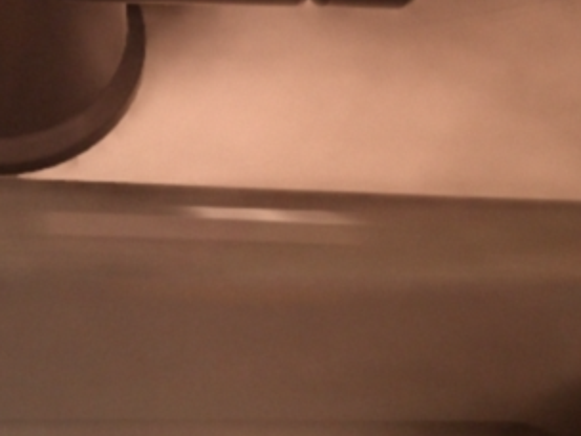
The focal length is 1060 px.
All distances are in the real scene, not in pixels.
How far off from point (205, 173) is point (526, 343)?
50 millimetres

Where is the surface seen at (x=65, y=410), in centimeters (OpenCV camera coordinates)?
(-3.7, 3.2, 17.5)

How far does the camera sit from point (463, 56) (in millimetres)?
148

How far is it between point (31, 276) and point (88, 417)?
6.1 centimetres

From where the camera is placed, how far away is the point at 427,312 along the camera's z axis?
0.446ft

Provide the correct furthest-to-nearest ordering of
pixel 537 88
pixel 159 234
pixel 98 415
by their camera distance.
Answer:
pixel 98 415, pixel 537 88, pixel 159 234

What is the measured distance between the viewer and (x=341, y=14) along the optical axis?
14.9 centimetres

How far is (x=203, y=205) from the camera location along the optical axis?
128 mm

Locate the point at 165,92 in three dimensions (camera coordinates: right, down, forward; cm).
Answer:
(-1.7, -1.7, 14.1)

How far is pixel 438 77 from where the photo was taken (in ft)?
0.480

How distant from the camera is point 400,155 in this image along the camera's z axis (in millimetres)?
141

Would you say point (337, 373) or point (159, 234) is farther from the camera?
point (337, 373)

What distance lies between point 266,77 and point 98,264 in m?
0.036

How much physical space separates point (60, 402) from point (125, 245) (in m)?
0.056

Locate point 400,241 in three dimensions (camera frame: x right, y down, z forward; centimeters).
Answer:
(1.3, 0.3, 12.9)

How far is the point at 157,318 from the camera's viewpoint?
0.137 meters

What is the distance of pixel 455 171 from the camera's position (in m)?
0.141

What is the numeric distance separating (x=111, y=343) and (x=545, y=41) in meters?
0.074

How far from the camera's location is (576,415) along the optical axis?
0.584 ft

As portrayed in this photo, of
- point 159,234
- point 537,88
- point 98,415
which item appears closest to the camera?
point 159,234

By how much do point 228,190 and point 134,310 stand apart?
2.0cm
